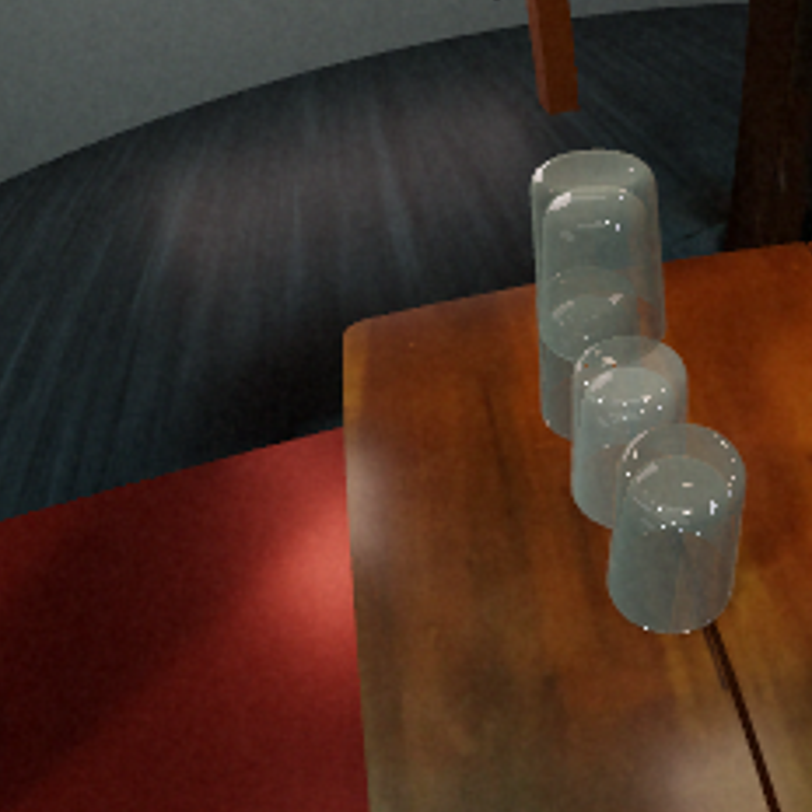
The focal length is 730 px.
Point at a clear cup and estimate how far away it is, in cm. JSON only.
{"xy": [666, 509], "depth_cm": 21.3}
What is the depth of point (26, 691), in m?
0.47
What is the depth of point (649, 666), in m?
0.25
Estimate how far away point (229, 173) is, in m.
1.76
